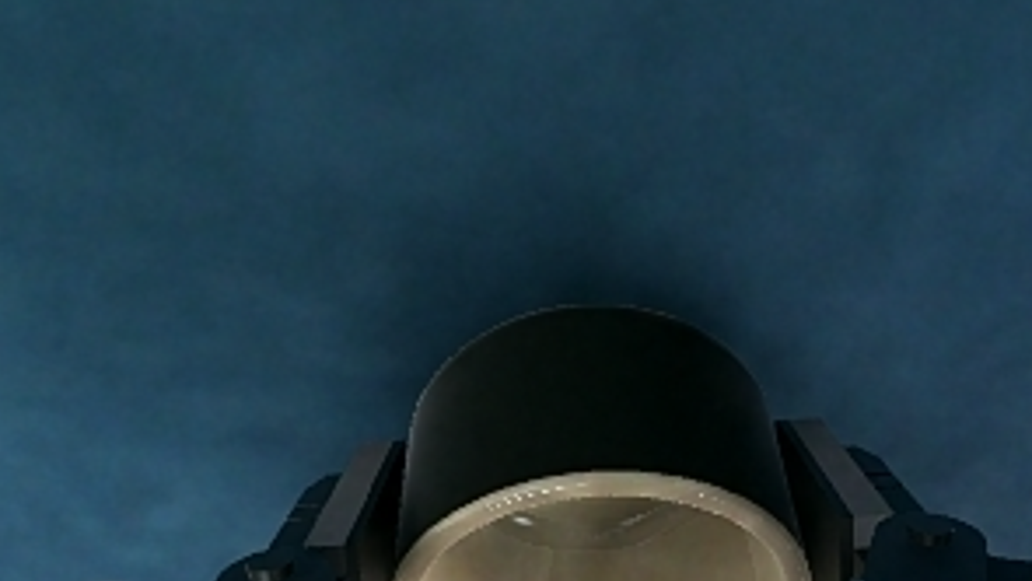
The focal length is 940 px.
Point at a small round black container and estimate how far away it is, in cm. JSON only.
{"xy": [617, 561], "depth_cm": 16.3}
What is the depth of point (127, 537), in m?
0.177
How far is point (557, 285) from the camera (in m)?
0.146
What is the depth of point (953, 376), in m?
0.162
